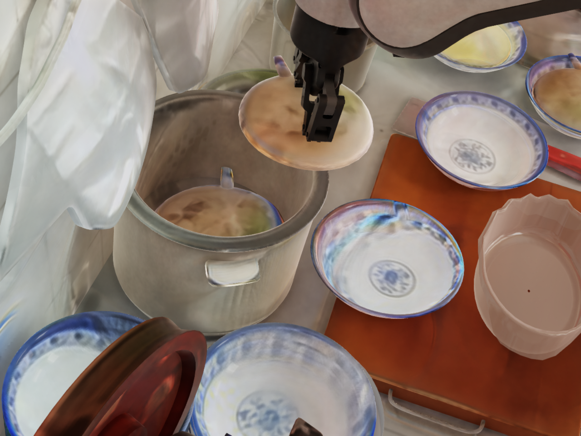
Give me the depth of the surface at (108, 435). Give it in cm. Roughly 61.5 centimeters
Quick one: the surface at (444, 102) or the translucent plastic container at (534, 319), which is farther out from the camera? The surface at (444, 102)
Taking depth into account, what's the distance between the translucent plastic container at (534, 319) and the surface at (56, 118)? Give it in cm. Roughly 64.0 centimeters
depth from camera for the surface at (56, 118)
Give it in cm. Roughly 73.6 centimeters
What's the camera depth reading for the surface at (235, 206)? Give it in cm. Roughly 109.3 centimeters
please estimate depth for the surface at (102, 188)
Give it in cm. Roughly 80.0 centimeters
